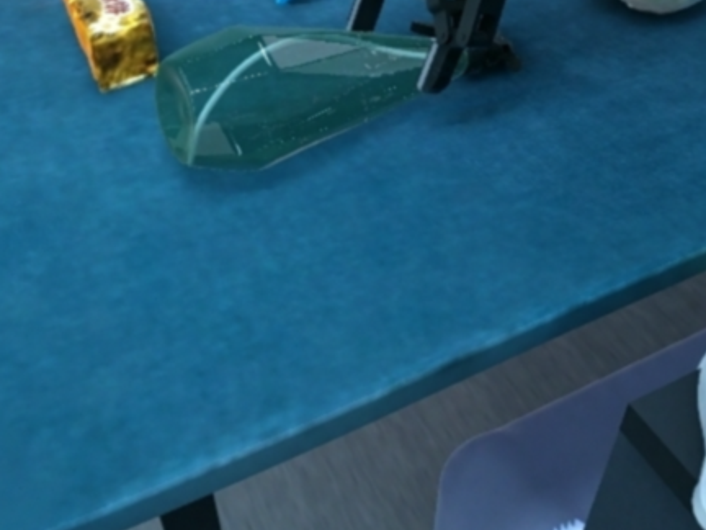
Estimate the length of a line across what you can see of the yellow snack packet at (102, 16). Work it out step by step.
Actual size ≈ 6.0 cm
Edges: (75, 27), (143, 1)
Apparent size = sqrt((143 - 75)^2 + (27 - 1)^2) = 73 px
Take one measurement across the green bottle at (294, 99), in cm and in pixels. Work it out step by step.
Actual size ≈ 18.2 cm
Edges: (155, 94), (403, 104)
Apparent size = sqrt((403 - 155)^2 + (104 - 94)^2) = 248 px
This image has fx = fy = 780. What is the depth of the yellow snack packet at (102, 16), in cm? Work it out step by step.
Depth = focal length * actual size / apparent size = 780 * 6.0 / 73 = 64.1 cm
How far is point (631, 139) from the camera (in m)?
0.58
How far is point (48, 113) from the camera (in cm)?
61.1
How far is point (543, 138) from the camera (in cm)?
58.2
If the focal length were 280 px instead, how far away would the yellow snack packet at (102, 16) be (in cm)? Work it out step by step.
Depth = focal length * actual size / apparent size = 280 * 6.0 / 73 = 23.0 cm
